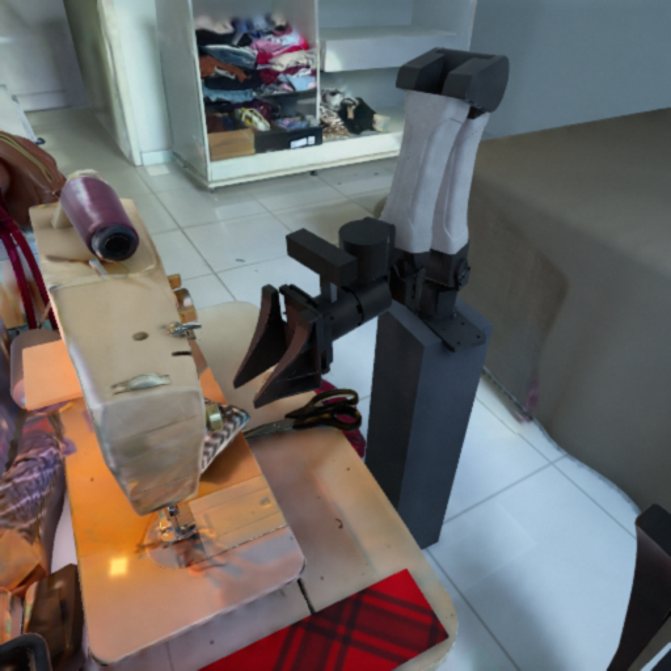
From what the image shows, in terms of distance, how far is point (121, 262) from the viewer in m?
0.48

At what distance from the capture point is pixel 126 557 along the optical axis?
0.46 meters

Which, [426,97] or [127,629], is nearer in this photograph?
[127,629]

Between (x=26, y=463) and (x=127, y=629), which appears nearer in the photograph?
(x=127, y=629)

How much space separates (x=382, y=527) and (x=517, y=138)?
5.291ft

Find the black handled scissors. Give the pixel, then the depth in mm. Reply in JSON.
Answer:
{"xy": [320, 417], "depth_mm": 672}

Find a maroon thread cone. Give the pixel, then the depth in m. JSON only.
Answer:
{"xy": [80, 193], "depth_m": 0.484}

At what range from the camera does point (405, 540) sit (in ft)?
1.80

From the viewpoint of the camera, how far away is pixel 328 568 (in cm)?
52.3

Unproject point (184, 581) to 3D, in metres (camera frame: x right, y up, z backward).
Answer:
(-0.129, -0.210, -0.446)

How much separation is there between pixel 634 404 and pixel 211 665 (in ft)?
3.93

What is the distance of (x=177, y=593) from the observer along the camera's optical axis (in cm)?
43.8

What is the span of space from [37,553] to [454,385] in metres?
0.66

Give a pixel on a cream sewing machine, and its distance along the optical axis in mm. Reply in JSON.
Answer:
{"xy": [226, 523], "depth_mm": 491}

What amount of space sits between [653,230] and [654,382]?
1.202 ft

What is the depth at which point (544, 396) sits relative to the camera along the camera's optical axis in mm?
1525

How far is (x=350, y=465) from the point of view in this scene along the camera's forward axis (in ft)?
2.06

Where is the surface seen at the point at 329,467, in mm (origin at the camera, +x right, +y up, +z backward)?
(-7, -157, -624)

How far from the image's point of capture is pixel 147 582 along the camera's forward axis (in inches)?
17.50

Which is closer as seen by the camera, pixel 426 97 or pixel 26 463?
pixel 26 463
